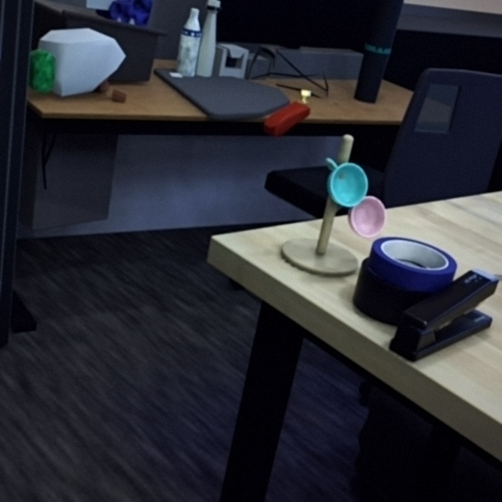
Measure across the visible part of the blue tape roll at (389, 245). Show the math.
True size ≈ 9.9 cm
Opposite edges: (369, 252), (454, 276)
Apparent size = sqrt((454 - 369)^2 + (276 - 252)^2) = 88 px
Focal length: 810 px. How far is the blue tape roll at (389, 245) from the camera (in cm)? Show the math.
Depth = focal length * true size / apparent size = 810 * 9.9 / 88 = 91.1 cm
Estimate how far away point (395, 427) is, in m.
1.849
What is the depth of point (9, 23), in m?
1.795
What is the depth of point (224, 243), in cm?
105.8
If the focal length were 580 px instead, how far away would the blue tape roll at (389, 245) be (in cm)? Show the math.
Depth = focal length * true size / apparent size = 580 * 9.9 / 88 = 65.2 cm
